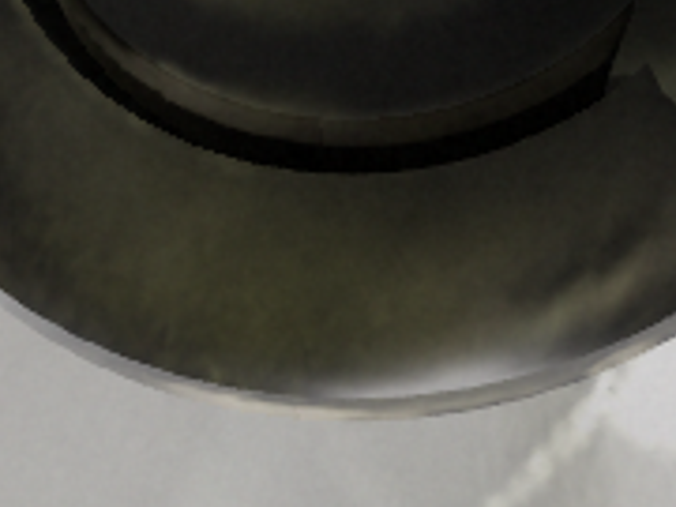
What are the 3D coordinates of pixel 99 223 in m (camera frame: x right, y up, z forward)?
(-0.021, 0.003, 0.569)

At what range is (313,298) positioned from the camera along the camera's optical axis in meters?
0.565

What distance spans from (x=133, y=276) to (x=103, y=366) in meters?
0.011

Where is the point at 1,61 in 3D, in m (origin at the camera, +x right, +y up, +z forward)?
(-0.030, 0.017, 0.576)

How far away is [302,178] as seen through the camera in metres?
0.566

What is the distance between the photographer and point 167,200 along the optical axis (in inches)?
22.37

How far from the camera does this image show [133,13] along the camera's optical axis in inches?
22.48

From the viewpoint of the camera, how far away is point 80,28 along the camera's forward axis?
22.84 inches

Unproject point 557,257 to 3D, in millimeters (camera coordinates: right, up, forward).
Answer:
(19, 0, 564)

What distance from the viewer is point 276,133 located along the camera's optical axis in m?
0.570

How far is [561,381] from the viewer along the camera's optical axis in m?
0.569

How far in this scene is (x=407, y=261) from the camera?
0.564 metres

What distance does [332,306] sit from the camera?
0.564 meters
